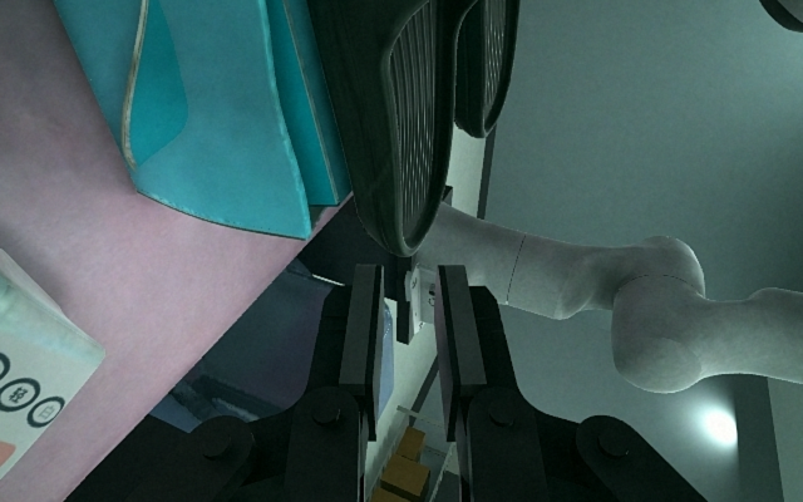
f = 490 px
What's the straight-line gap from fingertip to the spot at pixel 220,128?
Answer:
About 12.7 cm
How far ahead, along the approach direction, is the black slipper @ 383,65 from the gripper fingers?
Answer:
About 8.8 cm
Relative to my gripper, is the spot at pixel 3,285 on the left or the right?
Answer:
Left
